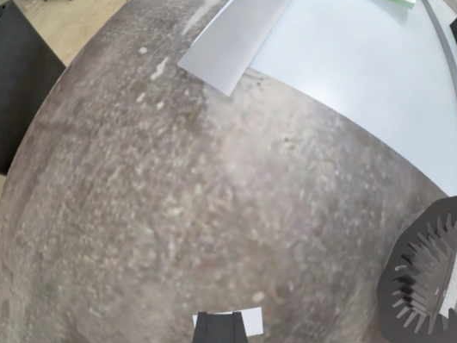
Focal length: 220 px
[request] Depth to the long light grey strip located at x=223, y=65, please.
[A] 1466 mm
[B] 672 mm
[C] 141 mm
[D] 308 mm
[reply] C
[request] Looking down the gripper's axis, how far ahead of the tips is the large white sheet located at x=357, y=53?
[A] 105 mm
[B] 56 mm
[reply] A
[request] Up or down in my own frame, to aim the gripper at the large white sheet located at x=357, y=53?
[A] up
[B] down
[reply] A
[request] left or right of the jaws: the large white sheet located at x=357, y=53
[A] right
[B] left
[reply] A
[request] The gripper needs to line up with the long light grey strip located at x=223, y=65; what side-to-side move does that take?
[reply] right 3 mm
